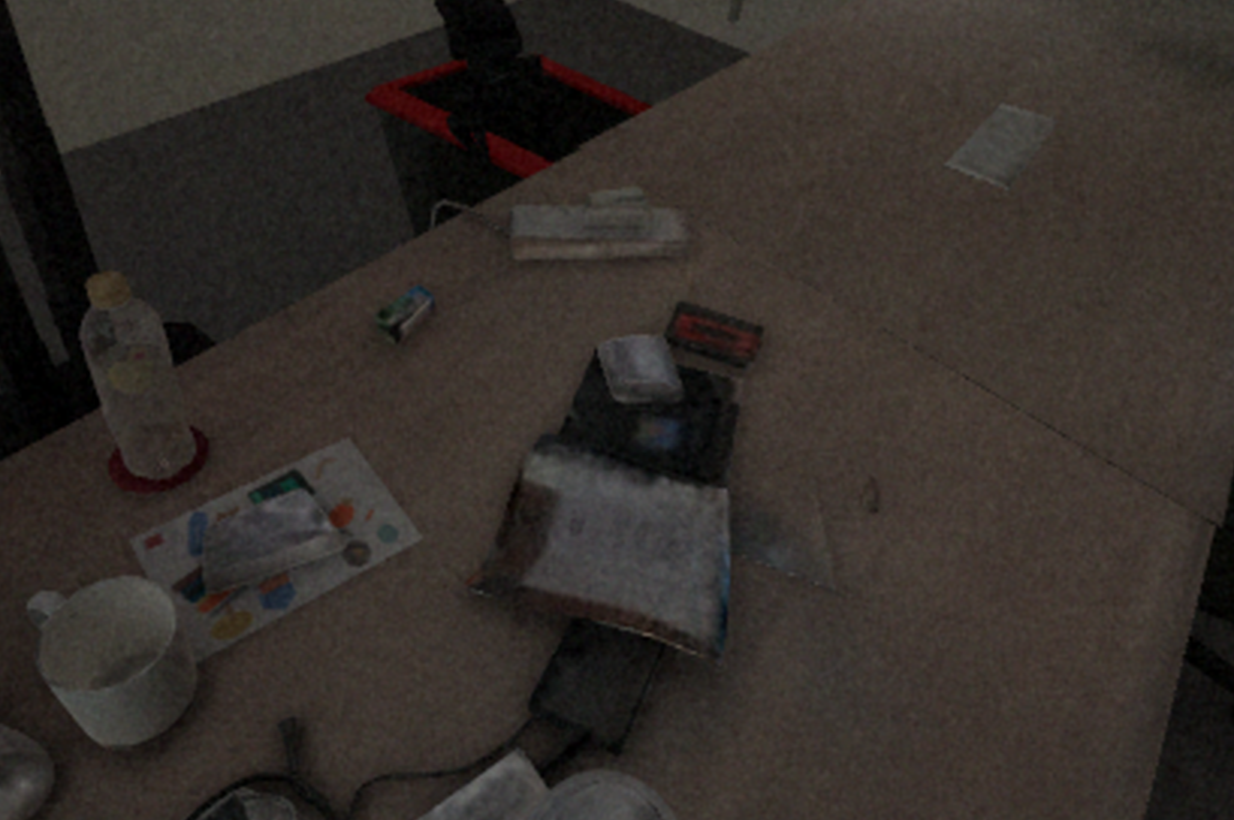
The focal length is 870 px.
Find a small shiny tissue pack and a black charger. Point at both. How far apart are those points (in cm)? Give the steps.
Small shiny tissue pack: at (279, 529), depth ~ 78.7 cm
Black charger: at (607, 700), depth ~ 70.0 cm
Gap across the image ~ 32.2 cm
Depth gap = 78.7 - 70.0 = 8.7 cm
Distance = sqrt(gap across the image**2 + depth gap**2) = sqrt(32.2**2 + 8.7**2) = 33.4 cm
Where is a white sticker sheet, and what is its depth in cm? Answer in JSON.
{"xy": [366, 535], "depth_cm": 81.4}
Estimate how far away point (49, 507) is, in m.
0.79
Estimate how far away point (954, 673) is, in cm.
78.7
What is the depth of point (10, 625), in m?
0.71
